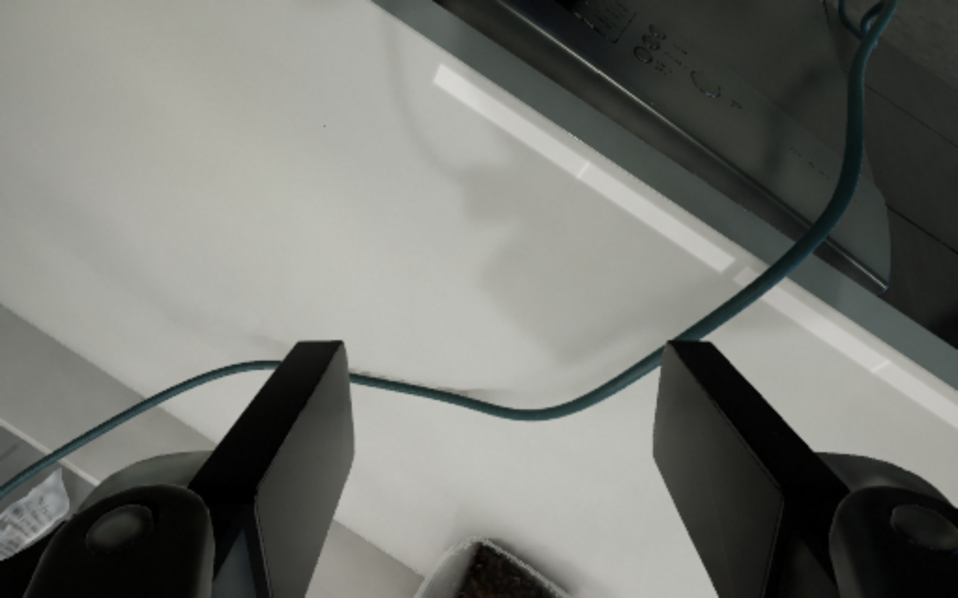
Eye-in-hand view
The separation between the fingertips and the surface at (x=391, y=68) measures twenty-five centimetres.
The separation between the fingertips and the surface at (x=300, y=208) measures thirty-three centimetres.
The separation between the fingertips and the surface at (x=923, y=268) measures forty-three centimetres.
